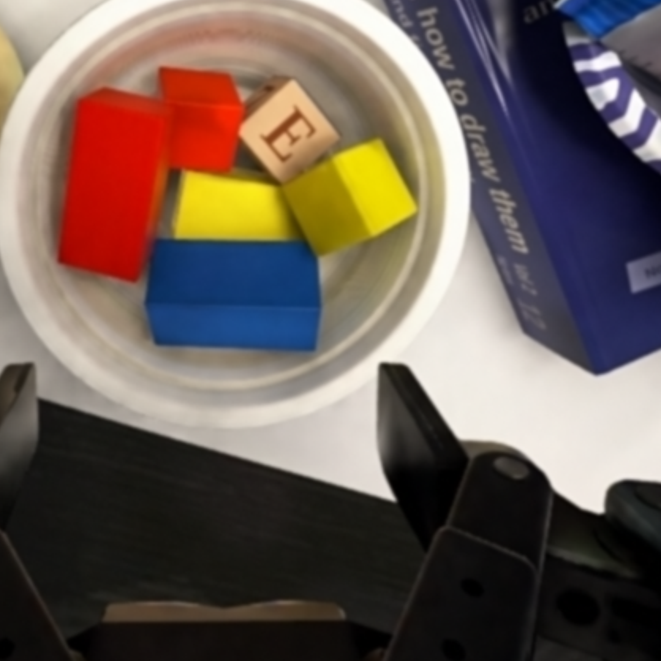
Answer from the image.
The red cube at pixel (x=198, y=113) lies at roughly 18.9 centimetres from the camera.
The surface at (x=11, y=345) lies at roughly 25.3 centimetres from the camera.
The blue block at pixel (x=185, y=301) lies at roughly 20.1 centimetres from the camera.
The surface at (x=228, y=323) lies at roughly 21.1 centimetres from the camera.
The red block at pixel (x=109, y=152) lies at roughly 17.4 centimetres from the camera.
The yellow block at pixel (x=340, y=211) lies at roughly 19.9 centimetres from the camera.
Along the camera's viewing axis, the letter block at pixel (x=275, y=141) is 20.7 centimetres out.
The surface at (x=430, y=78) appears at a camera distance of 18.8 centimetres.
